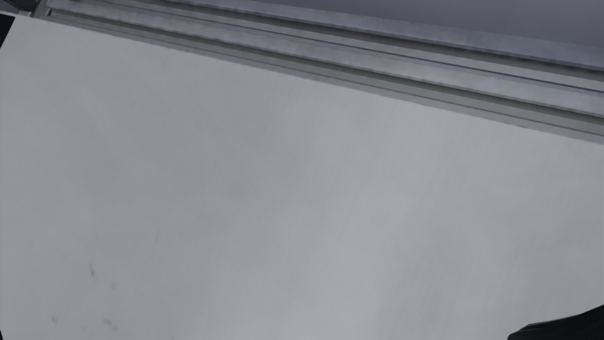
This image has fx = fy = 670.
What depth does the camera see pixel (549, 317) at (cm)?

28.5 cm

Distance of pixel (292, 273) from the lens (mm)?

364 mm

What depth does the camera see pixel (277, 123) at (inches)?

15.9 in

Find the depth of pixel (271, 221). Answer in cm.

38.3 cm

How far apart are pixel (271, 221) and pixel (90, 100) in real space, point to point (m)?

0.214 m

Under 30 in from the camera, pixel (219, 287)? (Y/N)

Y

